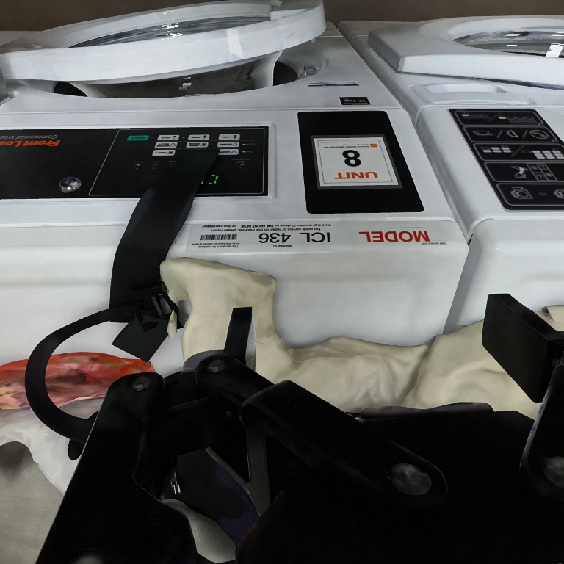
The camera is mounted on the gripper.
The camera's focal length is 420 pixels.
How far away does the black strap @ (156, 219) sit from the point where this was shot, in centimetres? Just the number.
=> 37.1
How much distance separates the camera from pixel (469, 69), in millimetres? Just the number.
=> 634
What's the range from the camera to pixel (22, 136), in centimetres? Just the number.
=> 48.3
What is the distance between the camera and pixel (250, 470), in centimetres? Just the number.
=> 9.8
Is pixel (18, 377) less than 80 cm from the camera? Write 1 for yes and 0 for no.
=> 1
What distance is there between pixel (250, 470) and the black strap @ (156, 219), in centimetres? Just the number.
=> 30.8
